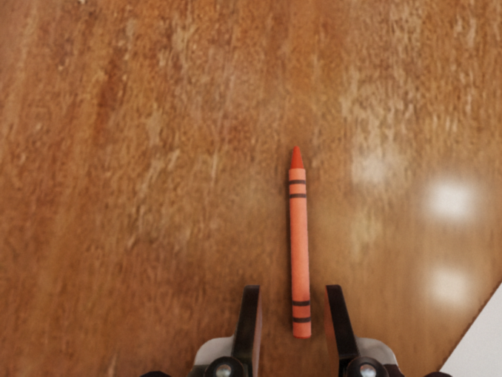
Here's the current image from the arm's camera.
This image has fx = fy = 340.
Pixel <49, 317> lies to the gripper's left.
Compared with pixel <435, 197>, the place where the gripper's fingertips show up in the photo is lower.
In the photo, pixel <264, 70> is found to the left of the gripper.
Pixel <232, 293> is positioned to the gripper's left.
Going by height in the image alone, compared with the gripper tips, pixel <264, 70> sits higher.
